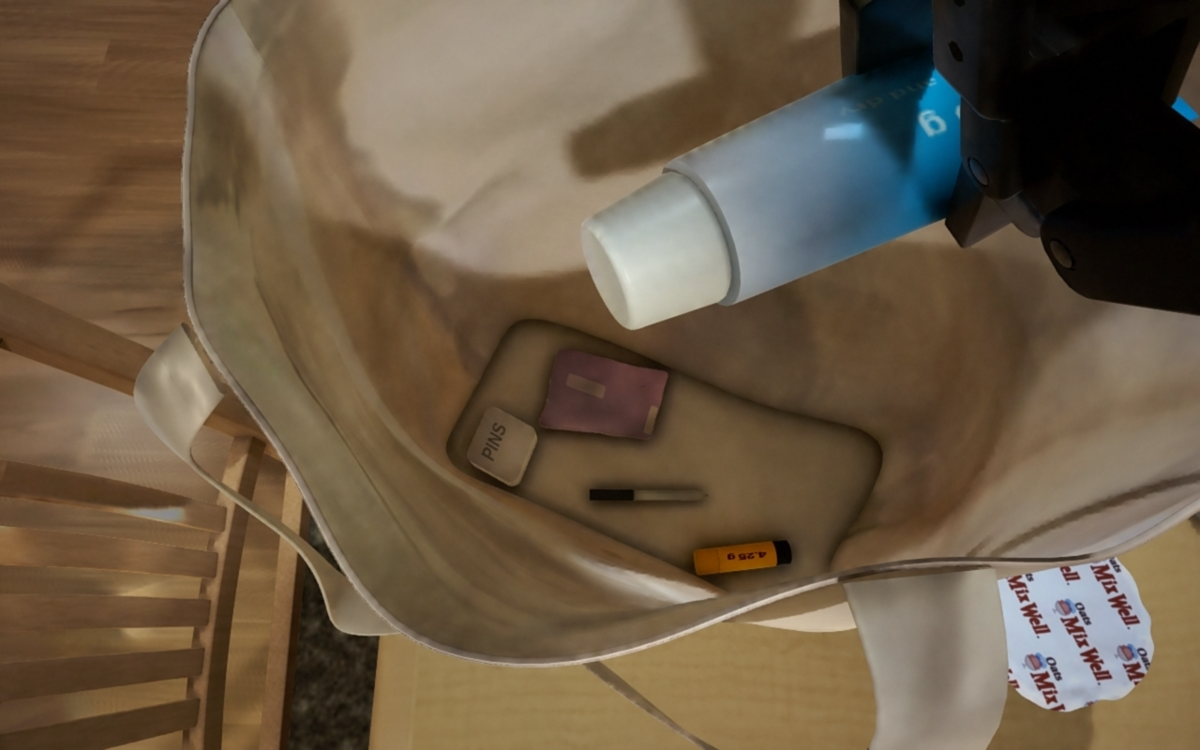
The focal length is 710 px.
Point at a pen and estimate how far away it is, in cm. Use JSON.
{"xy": [621, 494], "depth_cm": 47.6}
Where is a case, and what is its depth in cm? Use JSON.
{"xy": [503, 442], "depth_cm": 47.3}
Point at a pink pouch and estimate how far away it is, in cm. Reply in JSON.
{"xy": [593, 386], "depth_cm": 49.7}
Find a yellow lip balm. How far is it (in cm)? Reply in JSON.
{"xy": [756, 550], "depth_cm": 45.7}
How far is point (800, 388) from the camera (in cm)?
46.6
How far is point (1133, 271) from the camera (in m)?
0.086
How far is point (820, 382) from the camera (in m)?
0.452
